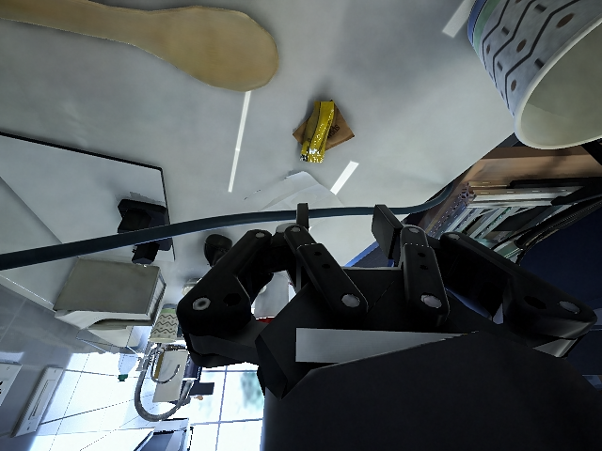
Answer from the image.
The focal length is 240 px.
Prompt: Find the distance between the wooden spoon at (x=198, y=40) and the camera. (Unit: inches)
Response: 7.7 inches

Prompt: depth from camera for the napkin holder at (x=116, y=335)
(Unit: inches)
Response: 23.2 inches

Prompt: Report the depth value at the blue cable at (x=167, y=230). (Unit: inches)
Response: 6.3 inches

Prompt: Distance, the spot at (x=174, y=214) to the blue cable at (x=167, y=230)? (Unit: inches)
Response: 10.8 inches

Prompt: Which of the brown sugar packet at (x=339, y=122) and the spot at (x=169, y=167) is the camera farther from?
Response: the spot at (x=169, y=167)

Prompt: What's the distance to the spot at (x=174, y=214) from the camera position? (Unit: inches)
Response: 15.8 inches

Prompt: What is the distance between the camera and the spot at (x=168, y=115)? (Unit: inches)
Response: 10.0 inches

